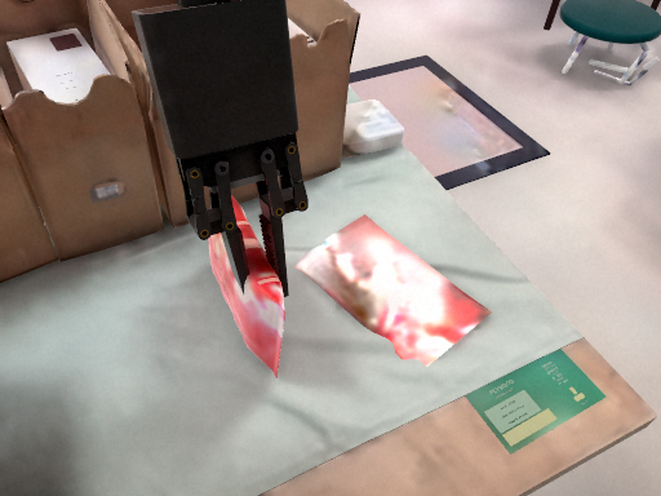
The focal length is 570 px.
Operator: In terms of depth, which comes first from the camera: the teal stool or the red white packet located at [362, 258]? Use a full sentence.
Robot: From the camera's viewpoint, the closer of the teal stool and the red white packet located at [362, 258] is the red white packet.
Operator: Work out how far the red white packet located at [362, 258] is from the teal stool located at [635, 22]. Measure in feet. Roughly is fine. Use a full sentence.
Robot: Measured point to point, the red white packet located at [362, 258] and the teal stool located at [635, 22] are 6 ft apart.
